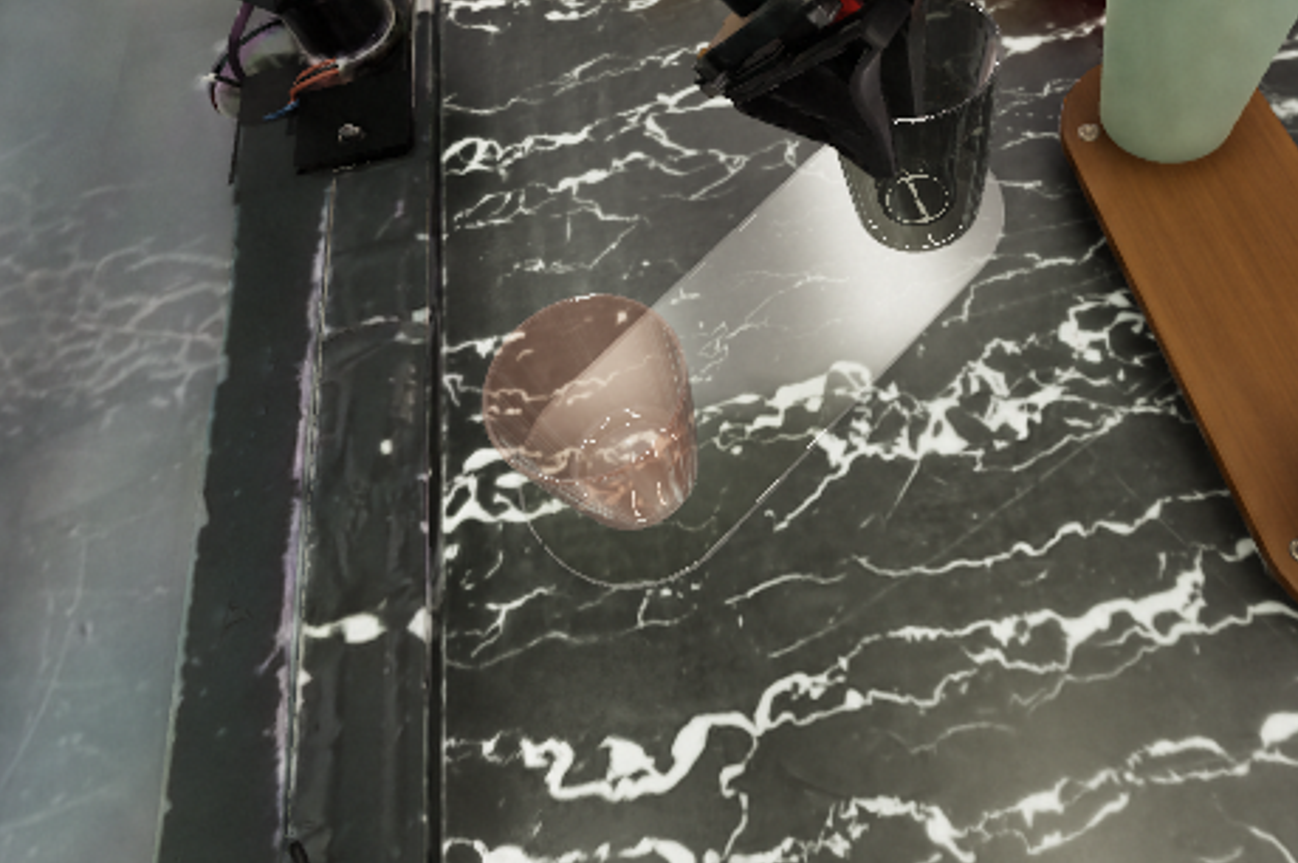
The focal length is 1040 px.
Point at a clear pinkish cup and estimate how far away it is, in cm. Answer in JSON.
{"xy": [579, 359], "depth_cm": 46.5}
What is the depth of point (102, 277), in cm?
61.5
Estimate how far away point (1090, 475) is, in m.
0.462
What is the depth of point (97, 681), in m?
0.485
